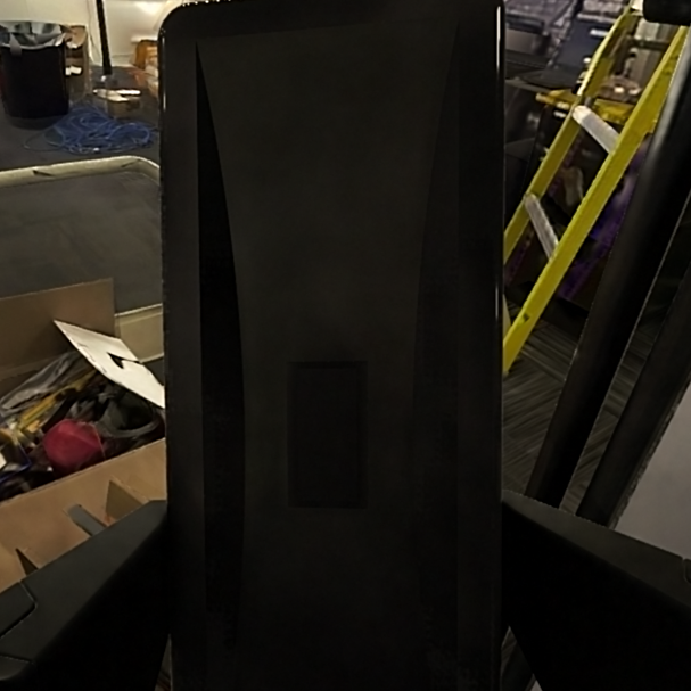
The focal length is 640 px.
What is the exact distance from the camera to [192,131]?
3.54 inches

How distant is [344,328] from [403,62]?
0.04 meters

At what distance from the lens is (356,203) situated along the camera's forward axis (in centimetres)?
8.9

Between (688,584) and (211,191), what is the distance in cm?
7.6

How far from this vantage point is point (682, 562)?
0.250 ft

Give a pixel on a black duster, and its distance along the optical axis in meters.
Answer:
(340,668), 0.089 meters

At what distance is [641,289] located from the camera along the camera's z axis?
0.34 metres

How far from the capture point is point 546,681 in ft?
0.29

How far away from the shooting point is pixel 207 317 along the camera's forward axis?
9.0 cm

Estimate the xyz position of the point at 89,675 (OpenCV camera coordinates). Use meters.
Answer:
(-0.026, 0.034, 0.062)

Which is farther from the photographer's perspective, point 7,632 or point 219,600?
point 219,600

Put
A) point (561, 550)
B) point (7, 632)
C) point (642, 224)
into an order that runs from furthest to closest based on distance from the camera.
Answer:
point (642, 224), point (561, 550), point (7, 632)

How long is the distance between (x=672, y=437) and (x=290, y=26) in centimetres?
36.7

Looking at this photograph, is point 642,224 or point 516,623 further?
point 642,224

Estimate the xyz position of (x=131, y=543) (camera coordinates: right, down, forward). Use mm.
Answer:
(-28, 26, 80)

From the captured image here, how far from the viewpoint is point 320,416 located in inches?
3.53

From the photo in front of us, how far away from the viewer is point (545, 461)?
0.42 meters

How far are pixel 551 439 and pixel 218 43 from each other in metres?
0.37
